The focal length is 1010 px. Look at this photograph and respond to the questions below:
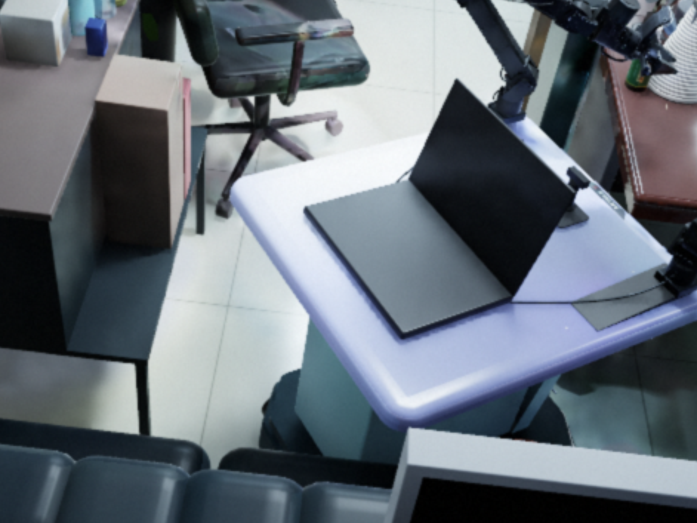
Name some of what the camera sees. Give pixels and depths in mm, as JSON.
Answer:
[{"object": "open notebook computer", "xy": [455, 191], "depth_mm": 2043}, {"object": "box", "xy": [45, 43], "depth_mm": 2243}, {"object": "carton", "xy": [138, 113], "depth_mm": 2206}]

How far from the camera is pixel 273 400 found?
252.2 cm

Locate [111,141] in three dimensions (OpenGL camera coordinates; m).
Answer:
(-0.531, 0.268, -2.268)

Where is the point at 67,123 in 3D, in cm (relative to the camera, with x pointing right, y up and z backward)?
(-59.7, 29.2, -214.7)

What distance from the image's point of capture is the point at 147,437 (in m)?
2.069

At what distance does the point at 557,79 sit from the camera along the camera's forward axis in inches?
102.62

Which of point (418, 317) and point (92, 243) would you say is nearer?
point (418, 317)

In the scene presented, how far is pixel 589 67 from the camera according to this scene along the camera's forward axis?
8.454 feet

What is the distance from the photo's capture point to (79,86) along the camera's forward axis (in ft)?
7.361

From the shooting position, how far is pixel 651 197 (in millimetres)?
2247

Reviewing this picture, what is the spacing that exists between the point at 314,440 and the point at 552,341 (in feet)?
2.403

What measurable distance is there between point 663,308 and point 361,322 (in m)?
0.622

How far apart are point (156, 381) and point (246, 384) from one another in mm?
241

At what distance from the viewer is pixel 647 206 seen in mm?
2259

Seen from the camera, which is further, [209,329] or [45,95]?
[209,329]

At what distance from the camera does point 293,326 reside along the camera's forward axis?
2.888 m

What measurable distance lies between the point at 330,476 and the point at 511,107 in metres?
0.944

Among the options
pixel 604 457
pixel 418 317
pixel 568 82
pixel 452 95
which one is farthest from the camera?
pixel 568 82
